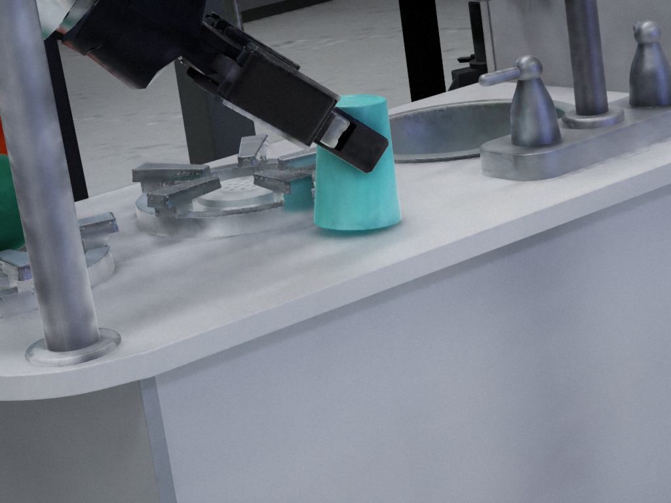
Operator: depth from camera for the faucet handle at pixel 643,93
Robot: 42.2 inches
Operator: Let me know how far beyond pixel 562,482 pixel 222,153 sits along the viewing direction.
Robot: 40.9 inches
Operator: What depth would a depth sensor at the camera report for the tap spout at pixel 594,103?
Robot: 41.1 inches
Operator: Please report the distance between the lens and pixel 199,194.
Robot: 39.3 inches
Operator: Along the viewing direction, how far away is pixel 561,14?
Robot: 48.4 inches
